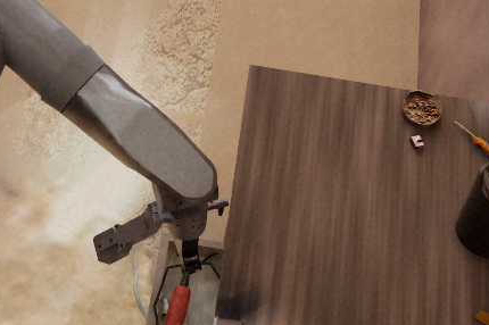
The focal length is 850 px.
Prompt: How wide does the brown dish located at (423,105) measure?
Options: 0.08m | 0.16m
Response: 0.08m

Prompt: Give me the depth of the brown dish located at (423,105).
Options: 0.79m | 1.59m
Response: 1.59m

